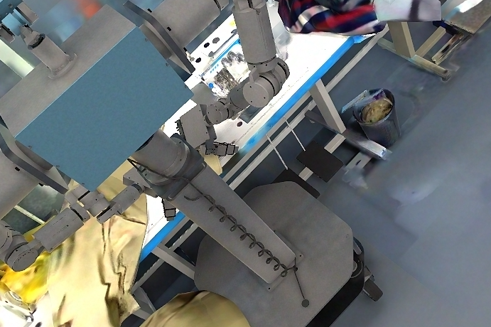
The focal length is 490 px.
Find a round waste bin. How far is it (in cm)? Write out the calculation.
Position in the image: (385, 131)
Edges: (363, 130), (394, 98)
Apparent size = √((394 − 363)² + (130 − 98)²) = 45 px
Real size ≈ 20.6 cm
Distance = focal length × real size ÷ apparent size = 490 × 20.6 ÷ 45 = 224.3 cm
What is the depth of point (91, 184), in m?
1.107
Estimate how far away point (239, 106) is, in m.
1.406
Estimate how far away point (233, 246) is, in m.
1.541
